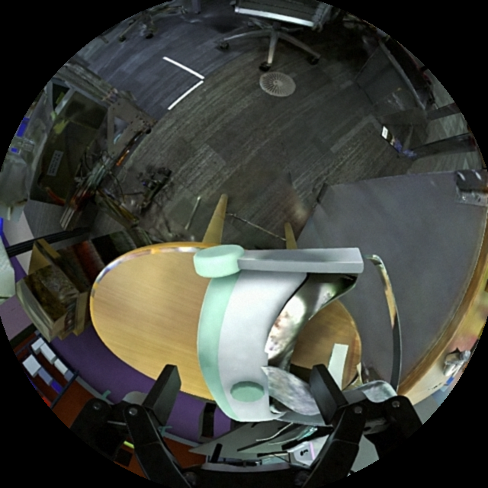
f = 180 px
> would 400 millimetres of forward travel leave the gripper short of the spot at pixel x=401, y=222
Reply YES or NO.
NO
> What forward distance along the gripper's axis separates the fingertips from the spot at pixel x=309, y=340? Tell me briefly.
Approx. 95 millimetres.
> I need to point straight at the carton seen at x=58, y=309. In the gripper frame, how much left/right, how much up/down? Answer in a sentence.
The gripper should go 423 millimetres left and 74 millimetres down.
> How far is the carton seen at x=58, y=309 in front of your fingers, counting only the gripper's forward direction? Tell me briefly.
Around 112 millimetres to go.
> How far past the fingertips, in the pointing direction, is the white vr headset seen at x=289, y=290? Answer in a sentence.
That'd be 8 millimetres.
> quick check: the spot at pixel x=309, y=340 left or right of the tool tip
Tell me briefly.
Right!
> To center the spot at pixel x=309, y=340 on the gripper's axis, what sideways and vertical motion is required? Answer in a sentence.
To center the spot at pixel x=309, y=340 on the tool axis, the gripper moves 85 millimetres right and 50 millimetres down.
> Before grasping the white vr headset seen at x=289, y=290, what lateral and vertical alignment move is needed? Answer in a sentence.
You'd go 27 millimetres right and 54 millimetres up.
